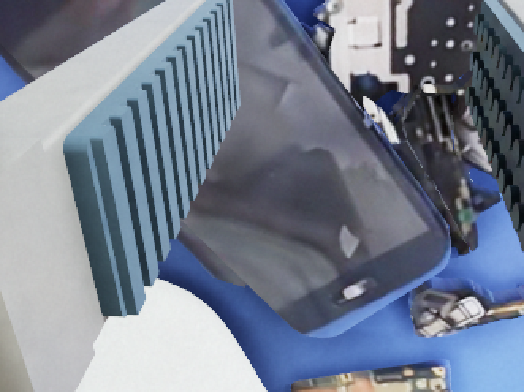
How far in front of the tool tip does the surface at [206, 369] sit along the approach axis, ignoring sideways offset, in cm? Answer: The gripper's remaining advance to be level with the surface at [206, 369] is 3.5 cm.
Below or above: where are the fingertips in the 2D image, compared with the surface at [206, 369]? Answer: The fingertips appear above the surface at [206, 369] in the 2D image.
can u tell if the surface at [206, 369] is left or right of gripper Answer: Relative to the end effector, the surface at [206, 369] falls on the left.
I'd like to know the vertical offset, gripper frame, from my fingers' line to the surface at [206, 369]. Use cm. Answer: According to the wrist camera, the surface at [206, 369] sits relative to the claw's center line at 11.2 cm down.
